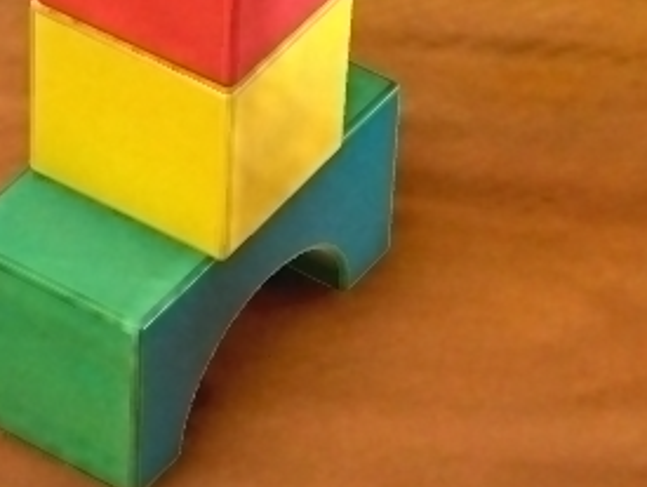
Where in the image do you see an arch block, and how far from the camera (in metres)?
[43,269], 0.593 metres

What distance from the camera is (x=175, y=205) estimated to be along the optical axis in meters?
0.593

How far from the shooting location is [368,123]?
61.9cm

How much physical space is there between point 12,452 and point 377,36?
10.1cm

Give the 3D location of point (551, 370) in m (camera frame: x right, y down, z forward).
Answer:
(0.031, 0.017, 0.629)

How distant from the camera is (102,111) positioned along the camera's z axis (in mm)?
591

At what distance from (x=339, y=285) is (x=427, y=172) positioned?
0.030 metres

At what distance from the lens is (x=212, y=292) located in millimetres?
599

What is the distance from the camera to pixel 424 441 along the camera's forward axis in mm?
617

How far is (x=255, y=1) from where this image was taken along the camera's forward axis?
570mm

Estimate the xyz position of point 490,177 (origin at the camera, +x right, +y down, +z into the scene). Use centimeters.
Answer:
(2.3, -0.9, 65.7)

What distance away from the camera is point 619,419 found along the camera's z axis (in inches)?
24.49

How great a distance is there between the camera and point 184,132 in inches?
23.00
